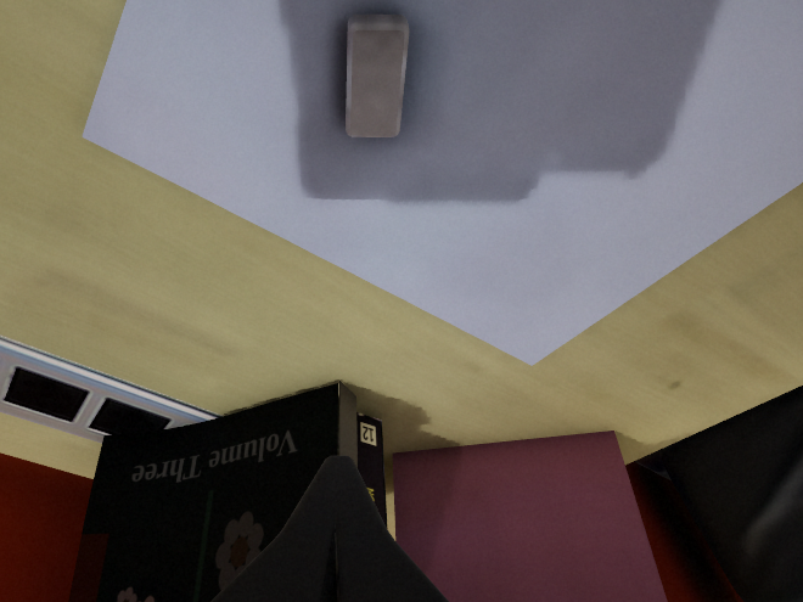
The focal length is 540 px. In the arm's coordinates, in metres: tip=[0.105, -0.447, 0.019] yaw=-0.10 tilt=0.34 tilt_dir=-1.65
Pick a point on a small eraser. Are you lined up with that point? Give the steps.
Small eraser: at (366, 40)
Spot straight below the gripper: (342, 180)
Offset right in the picture ~ 0.007 m
Offset up in the picture ~ 0.050 m
Picture right, in the arm's axes = (cos(yaw), sin(yaw)) = (cos(-0.10), sin(-0.10)) = (0.995, -0.100)
Picture up, in the arm's axes = (-sin(yaw), cos(yaw)) = (0.100, 0.995)
Move = offset right * picture right + offset up * picture up = 0.007 * (0.995, -0.100) + 0.050 * (0.100, 0.995) = (0.012, 0.049) m
New position = tip + move = (0.105, -0.447) + (0.012, 0.049) = (0.117, -0.398) m
Length of the move = sqrt(0.012**2 + 0.049**2) = 0.050 m
Lined up (within 0.02 m)? 0.050 >= 0.02, so no
